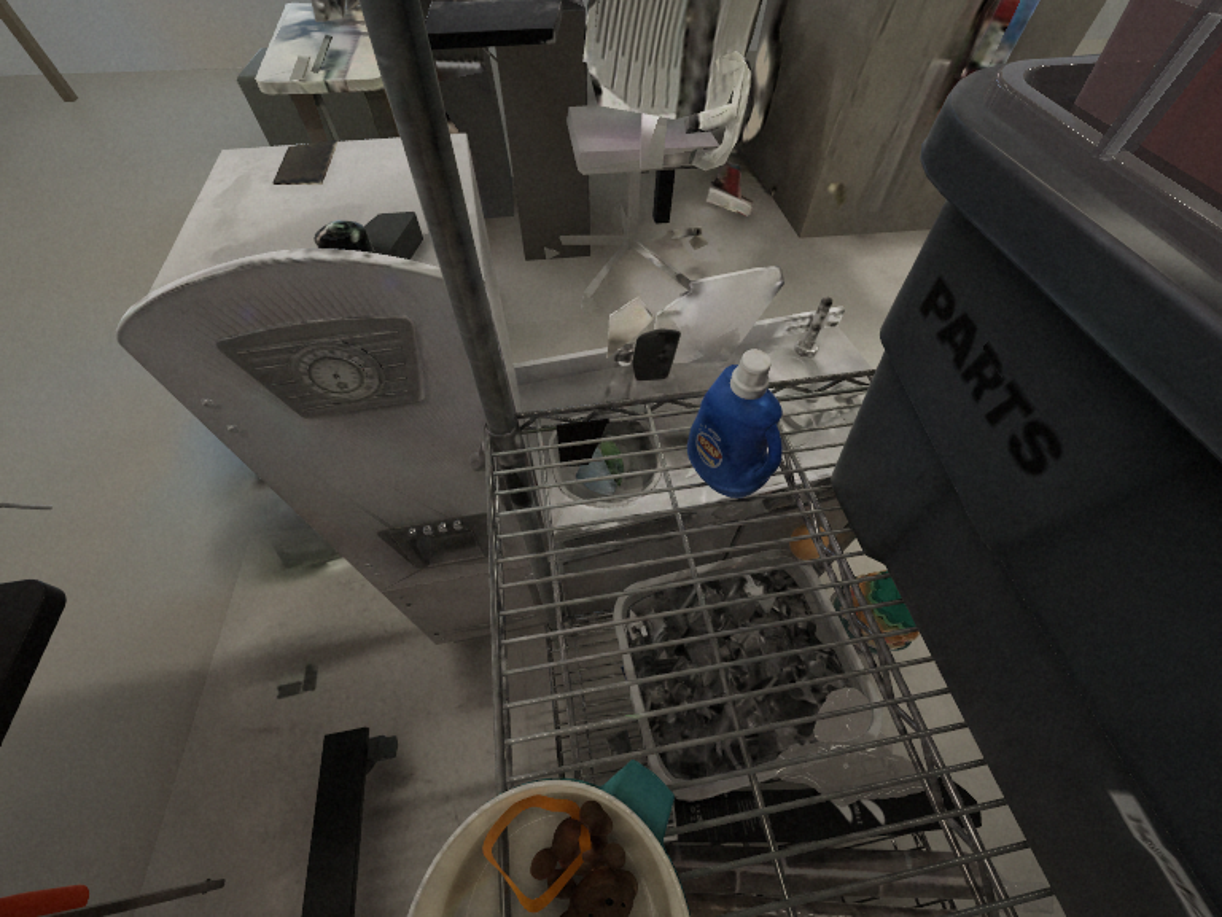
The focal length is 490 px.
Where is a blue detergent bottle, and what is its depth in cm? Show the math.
Location: (731, 437)
Edge pixels: (700, 407), (777, 468)
Apparent size = sqrt((777 - 700)**2 + (468 - 407)**2) = 98 px
Physical size ~ 7.0 cm
Distance = focal length * physical size / apparent size = 490 * 7.0 / 98 = 35.0 cm
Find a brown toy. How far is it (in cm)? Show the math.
Location: (616, 900)
Edge pixels: (482, 847), (625, 864)
Apparent size = sqrt((625 - 482)**2 + (864 - 847)**2) = 144 px
Physical size ~ 7.1 cm
Distance = focal length * physical size / apparent size = 490 * 7.1 / 144 = 24.2 cm
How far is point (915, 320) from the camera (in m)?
0.256
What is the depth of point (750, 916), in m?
0.255
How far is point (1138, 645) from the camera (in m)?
0.162
